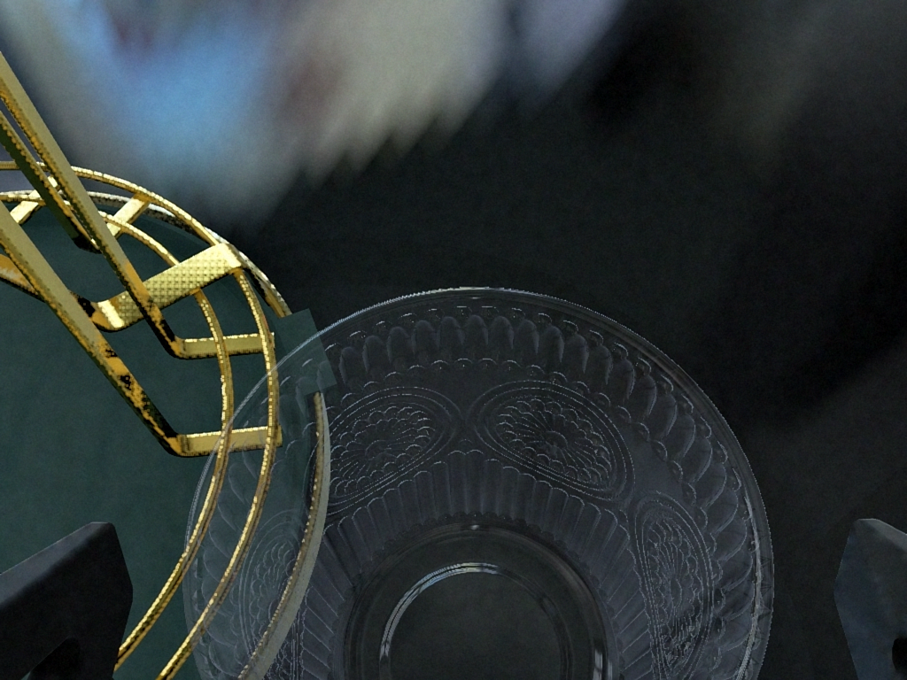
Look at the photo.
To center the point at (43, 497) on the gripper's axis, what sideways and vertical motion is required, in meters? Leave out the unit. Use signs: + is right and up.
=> -0.113, -0.060
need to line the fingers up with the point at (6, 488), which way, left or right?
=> left
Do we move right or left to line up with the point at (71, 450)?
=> left
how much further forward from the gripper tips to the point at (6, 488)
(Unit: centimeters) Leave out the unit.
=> 8.3
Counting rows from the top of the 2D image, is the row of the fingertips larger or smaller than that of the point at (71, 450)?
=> larger
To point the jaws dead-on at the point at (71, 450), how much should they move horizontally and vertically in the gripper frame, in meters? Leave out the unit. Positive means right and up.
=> -0.109, -0.053
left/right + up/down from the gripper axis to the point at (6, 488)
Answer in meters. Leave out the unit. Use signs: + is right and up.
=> -0.124, -0.059
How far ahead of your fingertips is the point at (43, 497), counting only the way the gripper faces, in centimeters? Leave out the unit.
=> 8.1
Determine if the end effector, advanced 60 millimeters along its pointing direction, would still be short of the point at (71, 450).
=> yes
